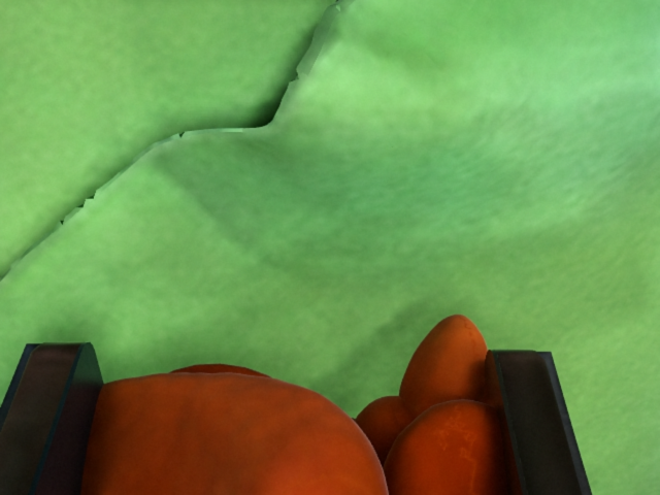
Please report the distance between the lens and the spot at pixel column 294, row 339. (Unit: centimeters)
About 12.7 cm.

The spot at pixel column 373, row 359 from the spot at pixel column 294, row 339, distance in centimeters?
About 1.4 cm.

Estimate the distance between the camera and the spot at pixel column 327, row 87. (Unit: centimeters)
About 9.0 cm.

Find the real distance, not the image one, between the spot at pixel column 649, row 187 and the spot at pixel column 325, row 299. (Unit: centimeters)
About 5.2 cm.

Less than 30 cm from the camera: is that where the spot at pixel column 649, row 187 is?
Yes.

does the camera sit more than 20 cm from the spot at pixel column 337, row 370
No.

